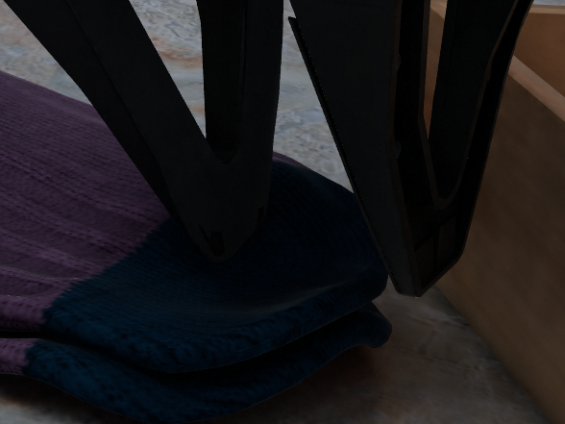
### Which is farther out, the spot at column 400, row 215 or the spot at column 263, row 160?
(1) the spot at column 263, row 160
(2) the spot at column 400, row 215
(1) the spot at column 263, row 160

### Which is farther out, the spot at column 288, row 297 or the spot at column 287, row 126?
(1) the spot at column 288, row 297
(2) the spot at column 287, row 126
(2) the spot at column 287, row 126

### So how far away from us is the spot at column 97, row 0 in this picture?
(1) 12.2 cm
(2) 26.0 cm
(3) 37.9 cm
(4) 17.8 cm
(2) 26.0 cm

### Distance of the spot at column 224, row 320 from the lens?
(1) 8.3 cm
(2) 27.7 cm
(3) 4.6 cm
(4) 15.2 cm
(2) 27.7 cm

